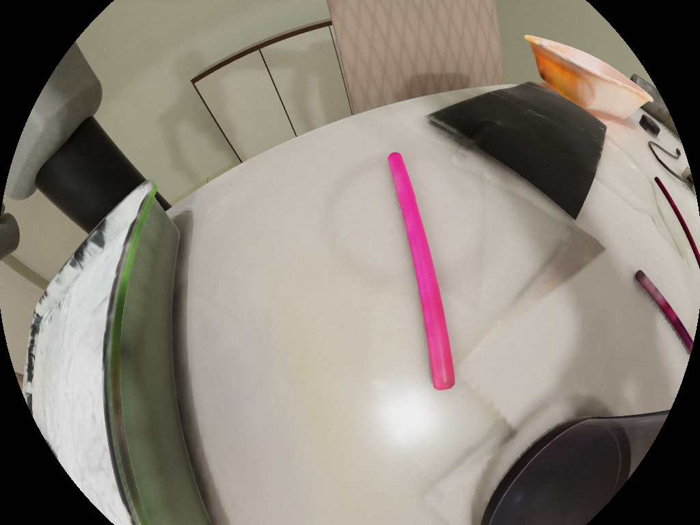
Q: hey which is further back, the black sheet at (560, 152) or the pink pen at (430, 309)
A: The black sheet.
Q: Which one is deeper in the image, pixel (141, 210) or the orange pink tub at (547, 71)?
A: The orange pink tub at (547, 71).
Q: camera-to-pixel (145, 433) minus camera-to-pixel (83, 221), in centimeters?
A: -12.2cm.
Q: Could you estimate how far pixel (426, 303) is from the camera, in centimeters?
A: 9.2cm.
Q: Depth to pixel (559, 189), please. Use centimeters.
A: 10.7cm.
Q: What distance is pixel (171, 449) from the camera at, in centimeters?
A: 7.0cm.
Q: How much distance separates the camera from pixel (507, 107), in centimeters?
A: 15.3cm.
